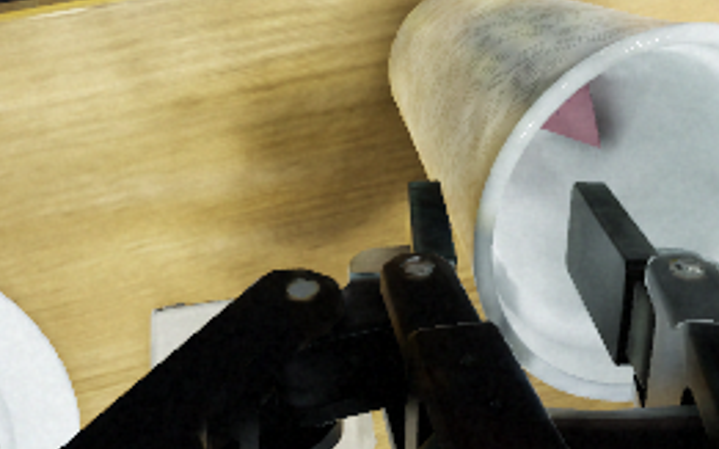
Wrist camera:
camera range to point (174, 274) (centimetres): 31
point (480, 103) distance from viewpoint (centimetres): 18
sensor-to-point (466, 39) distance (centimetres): 21
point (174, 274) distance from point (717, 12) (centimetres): 25
